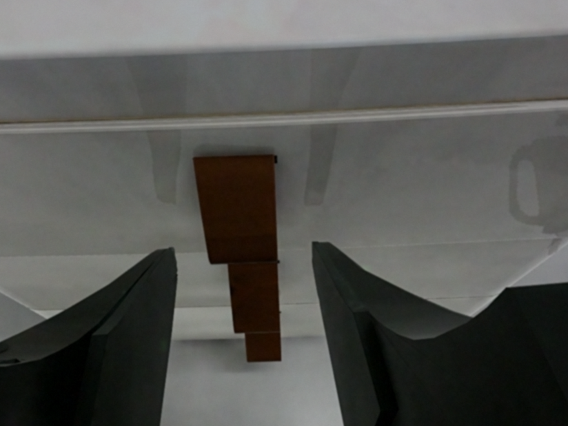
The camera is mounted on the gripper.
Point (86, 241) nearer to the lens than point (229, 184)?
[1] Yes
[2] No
2
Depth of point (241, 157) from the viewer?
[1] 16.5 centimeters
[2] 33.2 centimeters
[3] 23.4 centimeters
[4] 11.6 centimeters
4
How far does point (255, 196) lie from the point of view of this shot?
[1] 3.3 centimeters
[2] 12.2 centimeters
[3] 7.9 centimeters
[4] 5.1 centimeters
2
